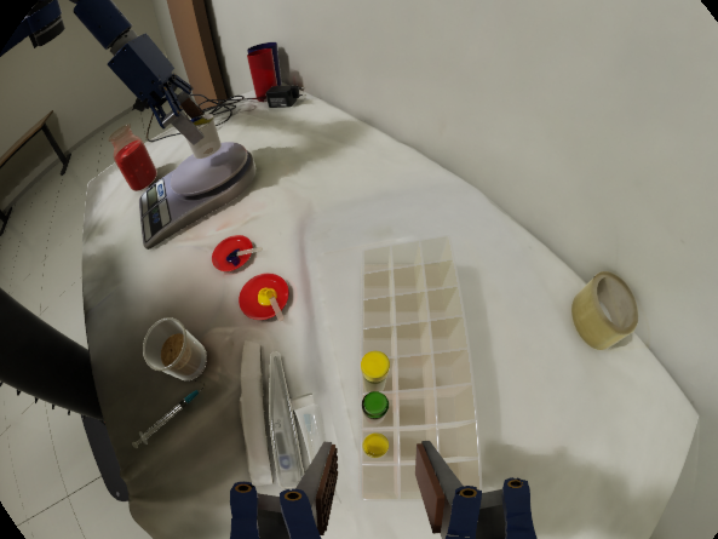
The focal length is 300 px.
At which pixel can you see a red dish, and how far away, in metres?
(251, 307), 0.328 metres

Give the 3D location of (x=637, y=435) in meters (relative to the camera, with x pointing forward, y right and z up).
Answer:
(0.207, 0.340, -0.202)

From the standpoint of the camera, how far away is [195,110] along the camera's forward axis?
38.1 cm

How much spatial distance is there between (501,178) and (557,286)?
6.68 inches

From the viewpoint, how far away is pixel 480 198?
41.9cm

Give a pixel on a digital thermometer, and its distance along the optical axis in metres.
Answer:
[283, 428], 0.243 metres

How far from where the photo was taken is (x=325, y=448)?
0.129m

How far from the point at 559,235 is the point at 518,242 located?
6.2cm

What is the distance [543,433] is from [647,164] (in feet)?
0.975

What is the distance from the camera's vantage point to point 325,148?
50.7 centimetres

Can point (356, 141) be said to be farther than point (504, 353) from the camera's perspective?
Yes

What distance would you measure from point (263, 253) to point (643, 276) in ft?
1.613

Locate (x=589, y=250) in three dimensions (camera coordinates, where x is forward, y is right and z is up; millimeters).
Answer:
(308, 301, 28)

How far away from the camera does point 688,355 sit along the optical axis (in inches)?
8.08

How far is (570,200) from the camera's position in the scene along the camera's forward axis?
11.81 inches

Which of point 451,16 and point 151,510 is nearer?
point 151,510

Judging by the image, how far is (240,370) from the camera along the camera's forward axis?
288 millimetres

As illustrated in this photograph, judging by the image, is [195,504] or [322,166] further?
[322,166]

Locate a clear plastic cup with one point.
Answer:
[187,357]

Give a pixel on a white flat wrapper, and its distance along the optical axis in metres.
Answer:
(253, 373), 0.280 metres

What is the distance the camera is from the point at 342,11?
403mm

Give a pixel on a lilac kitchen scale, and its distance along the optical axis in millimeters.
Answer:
[188, 191], 398 millimeters
